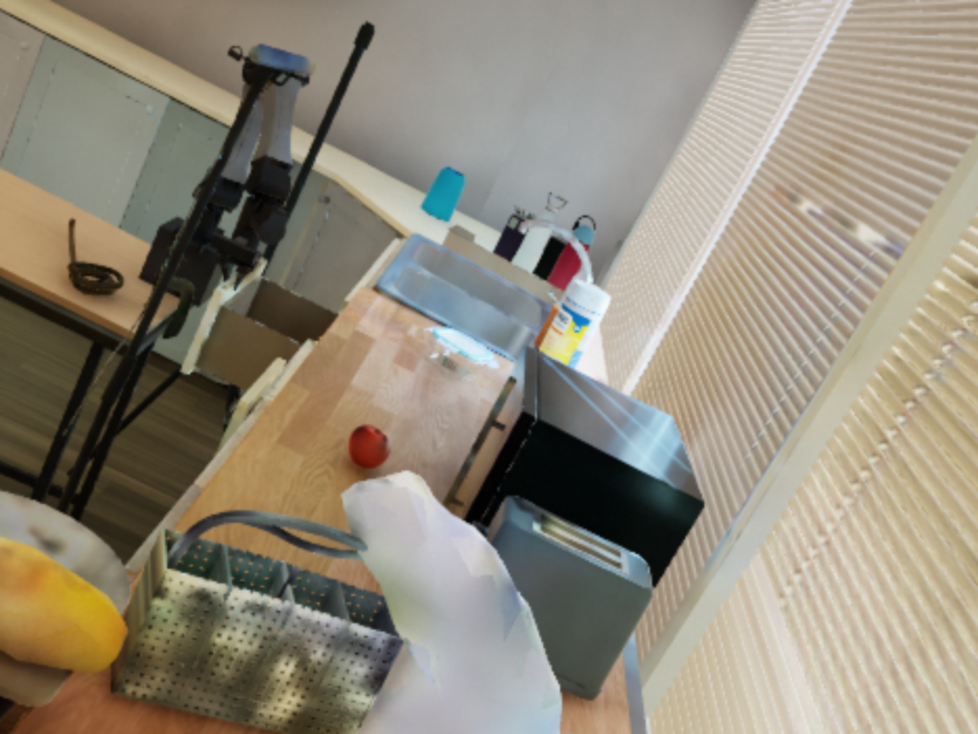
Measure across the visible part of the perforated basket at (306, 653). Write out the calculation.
Actual size ≈ 26.2 cm
Edge pixels: (134, 589), (398, 650)
Size in the image = √((398 - 134)² + (650 - 589)²) = 271 px
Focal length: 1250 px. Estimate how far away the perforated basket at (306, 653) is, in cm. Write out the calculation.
Distance from the camera = focal length × actual size / size in the image = 1250 × 26.2 / 271 = 120.8 cm
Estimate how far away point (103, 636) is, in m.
1.06
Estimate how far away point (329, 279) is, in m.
4.21
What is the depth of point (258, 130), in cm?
262.2
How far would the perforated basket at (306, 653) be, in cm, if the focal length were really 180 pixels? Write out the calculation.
Distance from the camera = focal length × actual size / size in the image = 180 × 26.2 / 271 = 17.4 cm
